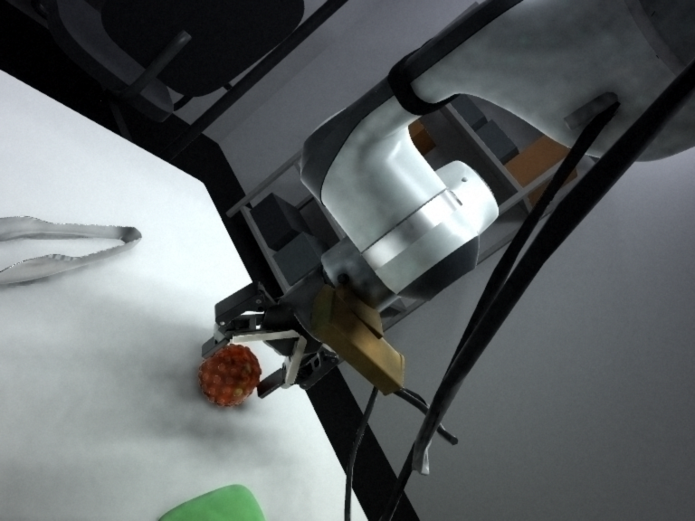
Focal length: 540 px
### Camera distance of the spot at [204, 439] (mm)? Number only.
556

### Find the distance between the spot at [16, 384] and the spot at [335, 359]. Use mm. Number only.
318

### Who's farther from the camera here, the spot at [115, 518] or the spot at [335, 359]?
spot at [335, 359]

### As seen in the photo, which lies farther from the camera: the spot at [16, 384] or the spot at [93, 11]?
spot at [93, 11]

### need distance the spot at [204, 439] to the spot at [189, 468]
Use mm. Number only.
45

